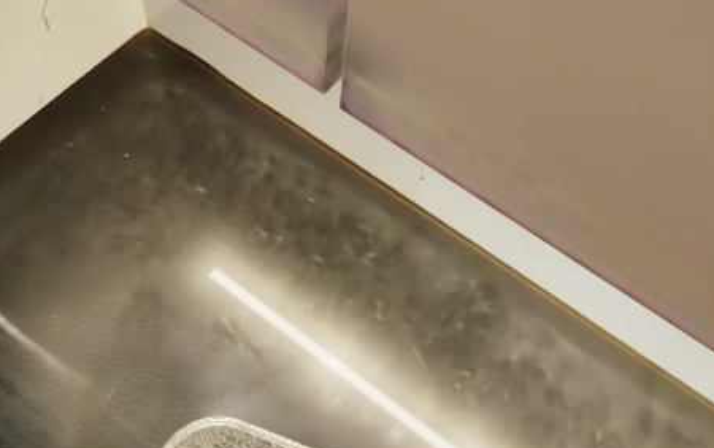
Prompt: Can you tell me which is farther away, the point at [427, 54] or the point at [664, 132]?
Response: point at [427, 54]

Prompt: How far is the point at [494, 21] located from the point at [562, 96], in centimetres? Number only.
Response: 1.8

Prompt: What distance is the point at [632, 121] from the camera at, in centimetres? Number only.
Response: 12.2

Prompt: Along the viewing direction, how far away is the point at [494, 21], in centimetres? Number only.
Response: 12.5

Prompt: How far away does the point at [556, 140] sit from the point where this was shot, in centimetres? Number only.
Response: 13.7

